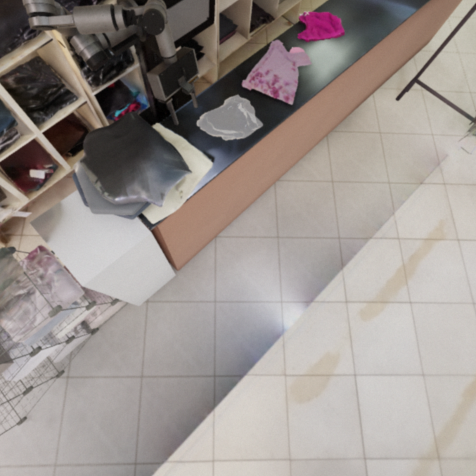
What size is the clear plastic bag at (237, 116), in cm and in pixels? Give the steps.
Real size ≈ 19.9 cm
Opposite edges: (210, 134), (253, 107)
Size in the image = √((253 − 210)² + (134 − 107)²) = 51 px
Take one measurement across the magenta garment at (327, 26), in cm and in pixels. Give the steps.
Real size ≈ 16.9 cm
Opposite edges: (305, 26), (343, 27)
Size in the image = √((343 − 305)² + (27 − 26)²) = 38 px
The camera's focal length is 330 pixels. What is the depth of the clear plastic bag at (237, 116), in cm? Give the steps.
Depth = focal length × real size ÷ size in the image = 330 × 19.9 ÷ 51 = 128.8 cm
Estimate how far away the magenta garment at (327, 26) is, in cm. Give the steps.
Depth = focal length × real size ÷ size in the image = 330 × 16.9 ÷ 38 = 146.8 cm
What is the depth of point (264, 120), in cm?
137.7
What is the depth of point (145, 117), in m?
2.167
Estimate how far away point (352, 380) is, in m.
2.022
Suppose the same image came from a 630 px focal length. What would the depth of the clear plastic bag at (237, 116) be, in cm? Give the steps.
Depth = focal length × real size ÷ size in the image = 630 × 19.9 ÷ 51 = 245.8 cm
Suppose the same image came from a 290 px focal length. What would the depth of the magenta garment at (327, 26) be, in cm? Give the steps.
Depth = focal length × real size ÷ size in the image = 290 × 16.9 ÷ 38 = 129.0 cm
